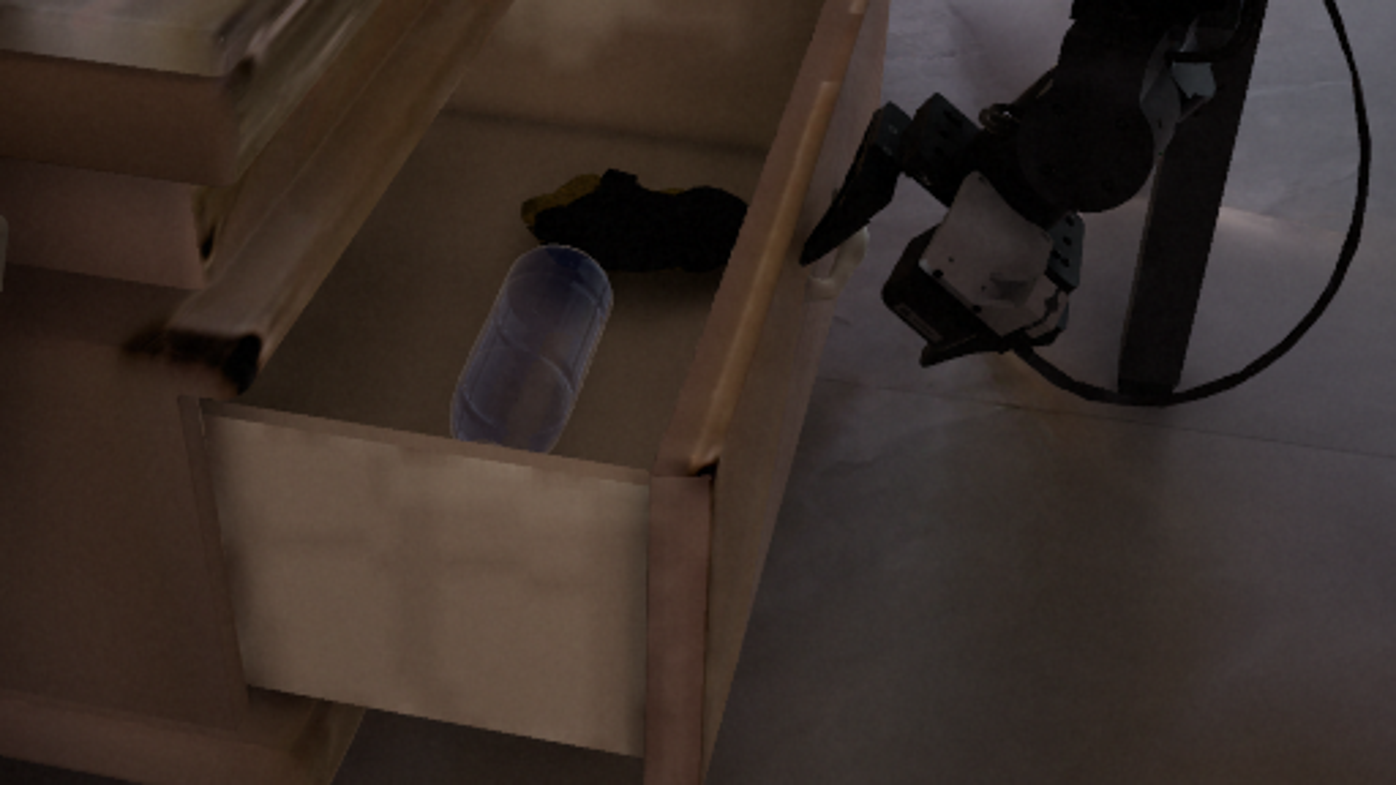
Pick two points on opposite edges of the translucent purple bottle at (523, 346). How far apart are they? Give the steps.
Physical size: about 6.4 cm
Edge pixels: (479, 329), (588, 371)
Size in the image = sqrt((588 - 479)^2 + (371 - 329)^2) = 117 px
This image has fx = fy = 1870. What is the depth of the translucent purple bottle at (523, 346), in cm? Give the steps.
Depth = focal length * physical size / size in the image = 1870 * 6.4 / 117 = 102.3 cm
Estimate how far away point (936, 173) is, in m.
0.854
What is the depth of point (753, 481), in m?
0.876
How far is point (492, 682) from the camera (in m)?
0.859
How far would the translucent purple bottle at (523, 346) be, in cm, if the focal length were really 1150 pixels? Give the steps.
Depth = focal length * physical size / size in the image = 1150 * 6.4 / 117 = 62.9 cm
